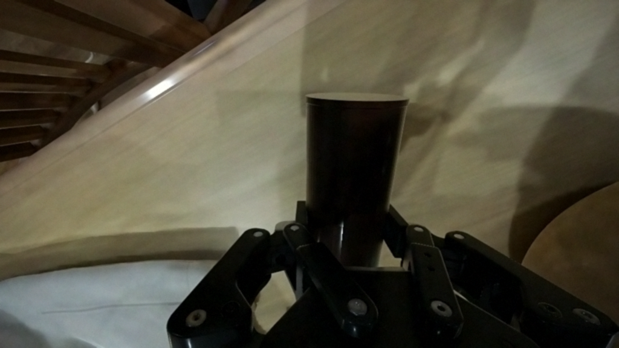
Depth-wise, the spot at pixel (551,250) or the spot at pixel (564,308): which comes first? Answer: The spot at pixel (564,308)
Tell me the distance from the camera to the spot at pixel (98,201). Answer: Approximately 20.5 cm
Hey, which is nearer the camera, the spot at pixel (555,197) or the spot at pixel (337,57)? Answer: The spot at pixel (337,57)
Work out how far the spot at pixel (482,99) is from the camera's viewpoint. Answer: Approximately 17.5 cm
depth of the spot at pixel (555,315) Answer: Approximately 7.1 cm
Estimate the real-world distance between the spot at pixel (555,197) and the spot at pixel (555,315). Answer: Approximately 21.2 cm
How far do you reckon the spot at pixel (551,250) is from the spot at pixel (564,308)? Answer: Approximately 14.0 cm
